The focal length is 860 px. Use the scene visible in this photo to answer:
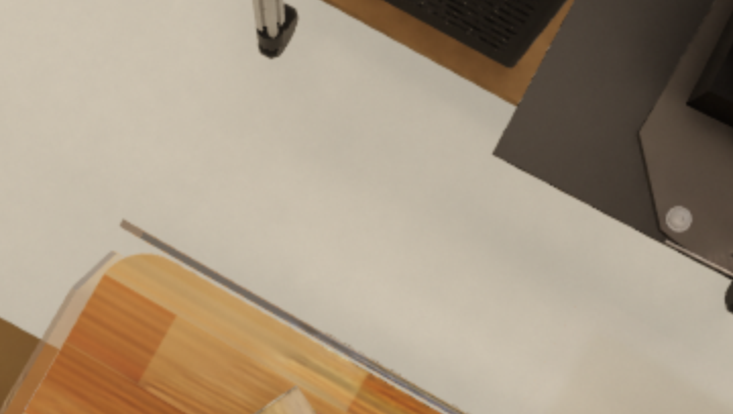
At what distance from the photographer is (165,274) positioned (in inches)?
12.41

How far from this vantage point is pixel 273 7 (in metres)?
0.744

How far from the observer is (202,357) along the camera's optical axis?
31.2 cm

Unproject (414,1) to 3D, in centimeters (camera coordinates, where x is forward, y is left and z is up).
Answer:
(68.8, -3.4, 15.7)

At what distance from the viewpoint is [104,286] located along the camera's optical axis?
313 mm

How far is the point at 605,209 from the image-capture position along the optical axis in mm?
314

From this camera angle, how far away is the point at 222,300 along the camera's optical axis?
315mm

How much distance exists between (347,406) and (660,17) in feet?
0.587

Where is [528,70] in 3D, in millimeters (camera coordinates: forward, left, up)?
(723, -127, 108)

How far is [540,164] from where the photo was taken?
315 millimetres

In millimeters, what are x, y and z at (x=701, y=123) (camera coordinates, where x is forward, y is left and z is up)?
(318, -115, 28)

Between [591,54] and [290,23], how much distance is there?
1.827ft

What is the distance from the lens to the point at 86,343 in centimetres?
30.9

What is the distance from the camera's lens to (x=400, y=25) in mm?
721
